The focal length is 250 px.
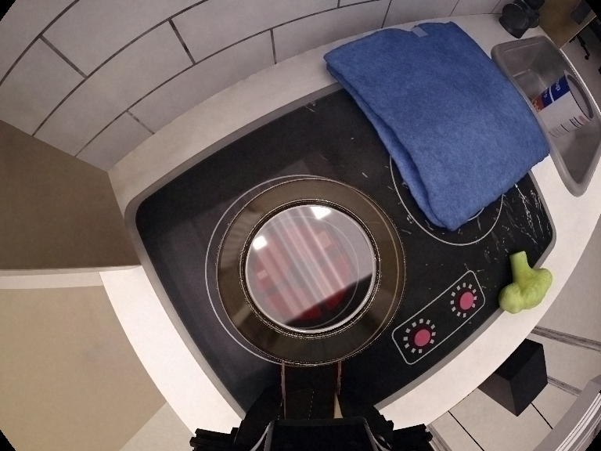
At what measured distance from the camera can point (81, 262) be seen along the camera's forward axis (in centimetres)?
8.4

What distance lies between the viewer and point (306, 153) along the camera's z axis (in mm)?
138

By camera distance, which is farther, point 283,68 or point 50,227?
point 283,68

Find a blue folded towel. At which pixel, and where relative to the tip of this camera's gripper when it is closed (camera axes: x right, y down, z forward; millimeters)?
(448, 89), offset (93, -186, 15)

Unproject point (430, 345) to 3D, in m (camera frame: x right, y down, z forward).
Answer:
(0.078, 0.073, 0.125)

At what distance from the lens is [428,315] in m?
0.128

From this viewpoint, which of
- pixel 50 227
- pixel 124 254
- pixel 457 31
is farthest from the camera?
pixel 457 31

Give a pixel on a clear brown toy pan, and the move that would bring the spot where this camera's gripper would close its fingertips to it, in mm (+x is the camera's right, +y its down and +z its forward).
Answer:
(347,253), offset (19, -82, 13)

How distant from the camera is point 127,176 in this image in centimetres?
14.3

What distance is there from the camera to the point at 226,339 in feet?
0.418

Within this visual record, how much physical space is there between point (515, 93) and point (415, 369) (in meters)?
0.224

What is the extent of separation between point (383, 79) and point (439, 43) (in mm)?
75

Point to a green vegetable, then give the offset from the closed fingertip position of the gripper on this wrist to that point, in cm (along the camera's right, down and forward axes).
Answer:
(524, 279), offset (13.8, -6.2, -0.2)

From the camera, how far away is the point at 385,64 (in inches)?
5.20

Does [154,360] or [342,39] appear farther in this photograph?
[342,39]

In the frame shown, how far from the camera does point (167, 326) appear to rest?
0.433ft

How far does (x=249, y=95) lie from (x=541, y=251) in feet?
0.808

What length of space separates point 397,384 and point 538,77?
474mm

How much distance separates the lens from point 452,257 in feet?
0.430

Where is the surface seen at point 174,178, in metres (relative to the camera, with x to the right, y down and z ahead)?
(-0.077, -0.028, 0.138)
